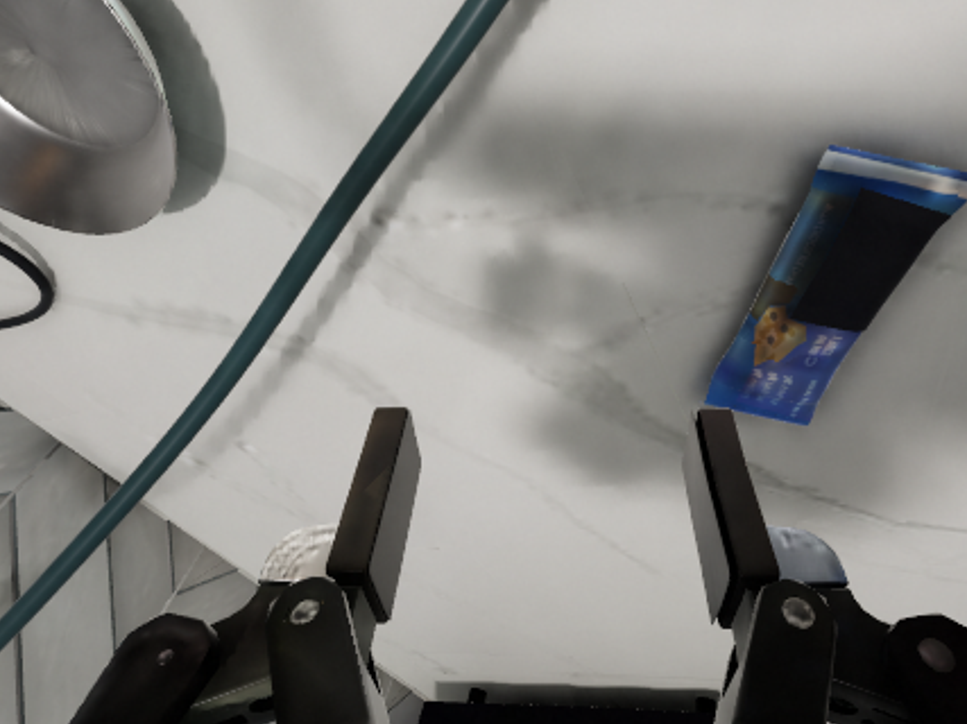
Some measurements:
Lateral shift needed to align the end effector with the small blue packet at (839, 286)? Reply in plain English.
Close to 105 millimetres right.
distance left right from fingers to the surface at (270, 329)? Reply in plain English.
My estimate is 92 millimetres left.
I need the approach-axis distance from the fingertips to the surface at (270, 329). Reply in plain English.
Estimated 56 millimetres.
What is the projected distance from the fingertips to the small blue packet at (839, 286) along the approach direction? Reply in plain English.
About 81 millimetres.
